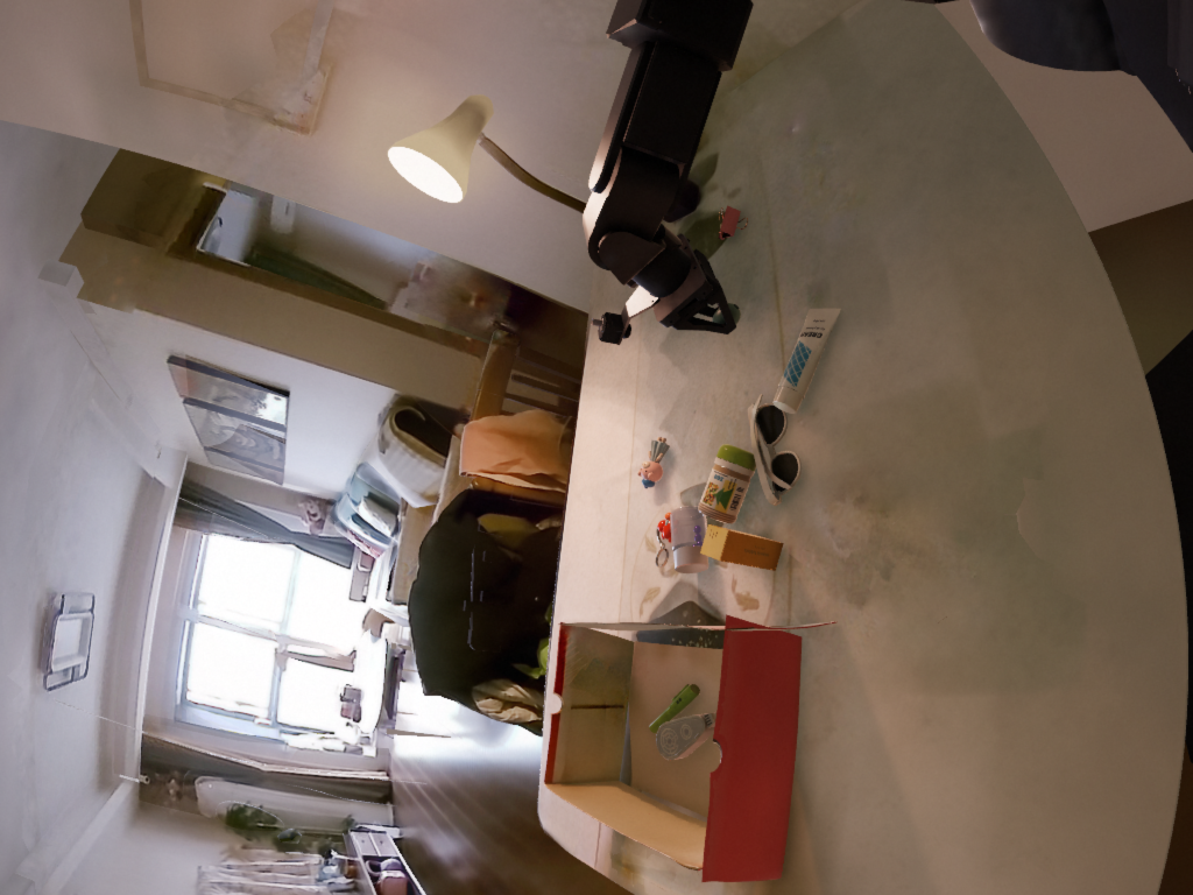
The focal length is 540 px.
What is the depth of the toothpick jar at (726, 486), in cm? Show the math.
Physical span ≈ 6.1 cm
Endpoints: (715, 519), (735, 463)
Span in pixels = √((735 − 715)² + (519 − 463)²) = 59 px
Depth = focal length × physical span / span in pixels = 540 × 6.1 / 59 = 55.8 cm
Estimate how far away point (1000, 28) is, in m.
0.143
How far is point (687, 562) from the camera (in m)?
0.561
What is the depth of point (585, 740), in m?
0.583
